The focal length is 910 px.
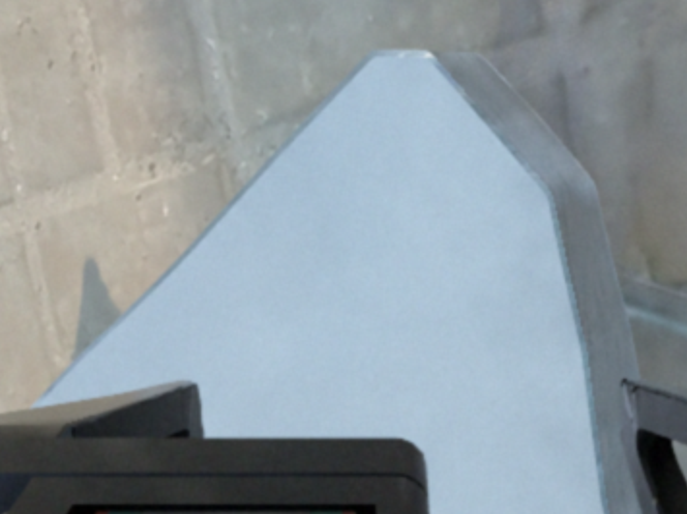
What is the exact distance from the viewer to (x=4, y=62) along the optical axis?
0.63 metres

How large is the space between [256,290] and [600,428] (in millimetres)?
149

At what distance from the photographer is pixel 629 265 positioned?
35.1cm

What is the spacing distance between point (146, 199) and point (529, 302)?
324 millimetres

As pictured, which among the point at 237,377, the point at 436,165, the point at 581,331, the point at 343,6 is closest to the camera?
the point at 581,331

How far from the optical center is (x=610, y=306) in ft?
0.94

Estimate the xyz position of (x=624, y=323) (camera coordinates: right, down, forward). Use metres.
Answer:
(0.092, 0.022, 0.293)

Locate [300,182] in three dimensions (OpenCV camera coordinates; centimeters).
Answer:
(-1.6, -2.8, 34.0)

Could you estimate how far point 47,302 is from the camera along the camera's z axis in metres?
0.64

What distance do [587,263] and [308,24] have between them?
0.22m

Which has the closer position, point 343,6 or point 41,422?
point 41,422

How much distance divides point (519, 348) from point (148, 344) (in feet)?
0.64

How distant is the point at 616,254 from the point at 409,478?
267 mm

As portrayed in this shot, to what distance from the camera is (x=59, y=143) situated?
1.968 ft

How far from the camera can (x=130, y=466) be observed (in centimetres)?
11.2

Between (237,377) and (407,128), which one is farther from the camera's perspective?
(237,377)

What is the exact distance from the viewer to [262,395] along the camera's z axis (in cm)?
37.0

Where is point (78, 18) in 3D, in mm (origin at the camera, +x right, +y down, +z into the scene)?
(-162, -146, 565)

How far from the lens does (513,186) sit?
0.28 m

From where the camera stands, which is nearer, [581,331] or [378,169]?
[581,331]

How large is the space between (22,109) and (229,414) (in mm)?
332

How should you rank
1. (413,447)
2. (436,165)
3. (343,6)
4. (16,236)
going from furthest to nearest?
(16,236) → (343,6) → (436,165) → (413,447)

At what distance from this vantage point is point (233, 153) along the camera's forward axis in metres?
0.50
